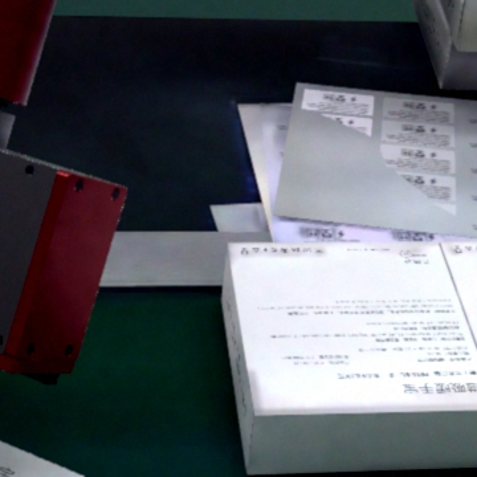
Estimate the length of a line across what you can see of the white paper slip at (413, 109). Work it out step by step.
True size ≈ 5.1 cm
Edges: (383, 107), (454, 113)
Apparent size = √((454 − 383)² + (113 − 107)²) = 71 px
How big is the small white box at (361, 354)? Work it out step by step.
True size ≈ 12.7 cm
Edges: (230, 359), (476, 351)
Apparent size = √((476 − 230)² + (359 − 351)²) = 246 px
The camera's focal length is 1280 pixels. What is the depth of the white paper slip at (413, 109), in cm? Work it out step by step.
Depth = focal length × true size ÷ apparent size = 1280 × 5.1 ÷ 71 = 91.9 cm
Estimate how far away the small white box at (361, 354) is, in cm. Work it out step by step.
Depth = focal length × true size ÷ apparent size = 1280 × 12.7 ÷ 246 = 66.1 cm
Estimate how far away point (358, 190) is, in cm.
81.5
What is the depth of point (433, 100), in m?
0.921
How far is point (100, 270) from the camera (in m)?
0.537
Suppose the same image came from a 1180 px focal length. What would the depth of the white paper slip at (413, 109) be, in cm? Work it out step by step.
Depth = focal length × true size ÷ apparent size = 1180 × 5.1 ÷ 71 = 84.8 cm
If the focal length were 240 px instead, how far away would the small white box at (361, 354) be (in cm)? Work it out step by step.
Depth = focal length × true size ÷ apparent size = 240 × 12.7 ÷ 246 = 12.4 cm
